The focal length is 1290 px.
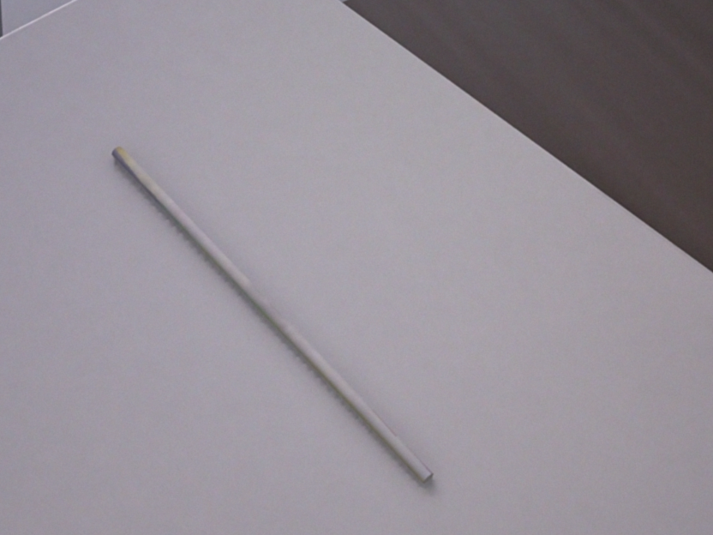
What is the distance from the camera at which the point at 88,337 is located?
33.0 cm

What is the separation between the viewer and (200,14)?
39.6 centimetres

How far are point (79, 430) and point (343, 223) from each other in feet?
0.302

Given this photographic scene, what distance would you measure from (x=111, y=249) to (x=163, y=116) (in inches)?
1.91

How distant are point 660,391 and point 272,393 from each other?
0.099m

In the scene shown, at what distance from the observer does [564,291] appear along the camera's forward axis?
348mm

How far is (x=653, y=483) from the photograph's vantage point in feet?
1.042

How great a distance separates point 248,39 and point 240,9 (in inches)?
0.50

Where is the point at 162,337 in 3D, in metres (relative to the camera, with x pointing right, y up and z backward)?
(-0.050, -0.018, -0.331)

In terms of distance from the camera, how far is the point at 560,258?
0.354 m

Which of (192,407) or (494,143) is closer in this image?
(192,407)

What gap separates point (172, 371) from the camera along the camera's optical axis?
326 mm

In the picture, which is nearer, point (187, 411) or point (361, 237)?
point (187, 411)

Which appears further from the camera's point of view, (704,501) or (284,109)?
(284,109)

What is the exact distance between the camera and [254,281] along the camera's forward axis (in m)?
0.343

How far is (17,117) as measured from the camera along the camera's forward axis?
36.9cm

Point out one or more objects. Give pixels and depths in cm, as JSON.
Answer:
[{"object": "grey pen", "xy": [171, 207], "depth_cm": 35.1}]

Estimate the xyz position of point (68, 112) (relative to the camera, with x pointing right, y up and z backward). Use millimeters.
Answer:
(-83, 45, -371)
